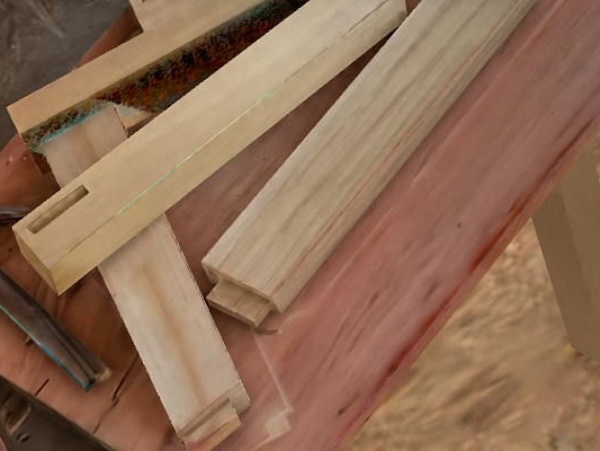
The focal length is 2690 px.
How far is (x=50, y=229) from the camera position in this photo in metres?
2.518

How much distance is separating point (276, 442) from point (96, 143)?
0.377 metres

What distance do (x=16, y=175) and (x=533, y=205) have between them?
1.745ft

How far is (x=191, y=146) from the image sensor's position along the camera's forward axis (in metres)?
2.554

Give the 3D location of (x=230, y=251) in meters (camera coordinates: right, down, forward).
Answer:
(-0.066, 0.025, 2.539)

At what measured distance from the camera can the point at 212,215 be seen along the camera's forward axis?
2613 millimetres

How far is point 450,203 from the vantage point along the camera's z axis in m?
2.551

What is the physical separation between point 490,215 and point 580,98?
0.497 ft

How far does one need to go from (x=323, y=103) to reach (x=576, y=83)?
252mm

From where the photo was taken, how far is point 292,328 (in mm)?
2519

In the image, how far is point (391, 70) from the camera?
8.568ft

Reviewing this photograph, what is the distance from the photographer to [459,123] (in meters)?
2.599

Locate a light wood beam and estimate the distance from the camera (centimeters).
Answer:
(186, 394), 245.8 centimeters

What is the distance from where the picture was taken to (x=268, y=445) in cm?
245.5

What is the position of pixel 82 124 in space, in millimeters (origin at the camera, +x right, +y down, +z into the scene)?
(-215, -100, 2655)
